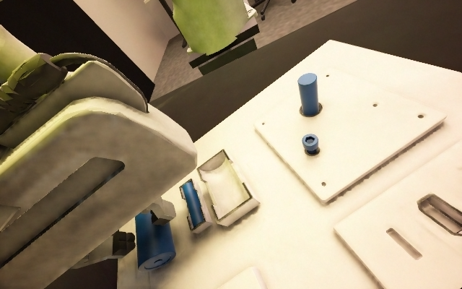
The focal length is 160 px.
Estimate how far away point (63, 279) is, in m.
0.227
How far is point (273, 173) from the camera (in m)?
0.165
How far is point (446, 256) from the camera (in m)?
0.089
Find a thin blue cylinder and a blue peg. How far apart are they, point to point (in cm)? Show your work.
Thin blue cylinder: at (191, 200), depth ≈ 17.5 cm
Blue peg: at (312, 97), depth ≈ 15.1 cm
Difference in the image plane ≈ 15.6 cm
Depth difference = 17.5 - 15.1 = 2.4 cm
Total distance = √(difference in the image plane² + depth difference²) = √(15.6² + 2.4²) = 15.8 cm
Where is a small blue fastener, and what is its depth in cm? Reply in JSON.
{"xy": [310, 140], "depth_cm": 14.2}
